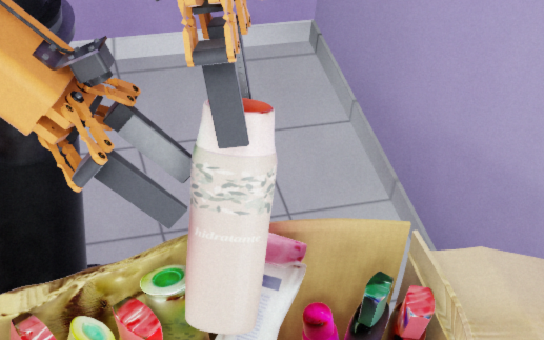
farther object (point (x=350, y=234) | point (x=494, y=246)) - Point (x=494, y=246).
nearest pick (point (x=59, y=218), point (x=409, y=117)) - Point (x=59, y=218).
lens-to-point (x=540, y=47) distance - 1.90 meters.
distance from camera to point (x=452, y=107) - 2.30 meters.
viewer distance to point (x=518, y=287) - 0.96 meters.
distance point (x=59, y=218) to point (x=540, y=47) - 1.01 meters.
